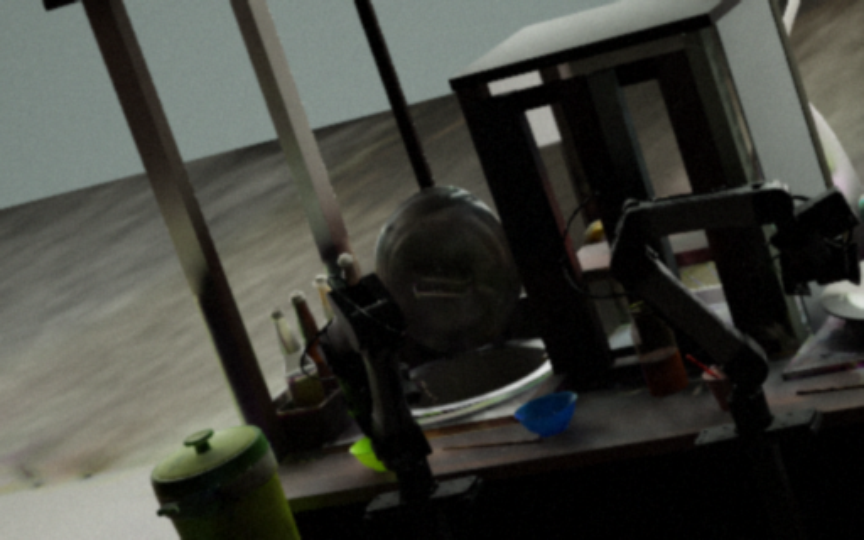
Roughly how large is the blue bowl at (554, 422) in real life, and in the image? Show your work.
Real span ~ 10.2 cm
Edges: (525, 427), (575, 402)
Span in pixels = sqrt((575 - 525)**2 + (427 - 402)**2) = 56 px
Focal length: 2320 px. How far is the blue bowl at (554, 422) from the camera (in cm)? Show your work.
Distance = focal length * real span / span in pixels = 2320 * 10.2 / 56 = 422.6 cm
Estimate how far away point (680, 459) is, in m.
4.228
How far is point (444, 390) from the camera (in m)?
4.851
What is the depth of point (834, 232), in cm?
370.5
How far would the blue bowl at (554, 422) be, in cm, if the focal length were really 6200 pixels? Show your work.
Distance = focal length * real span / span in pixels = 6200 * 10.2 / 56 = 1129.3 cm
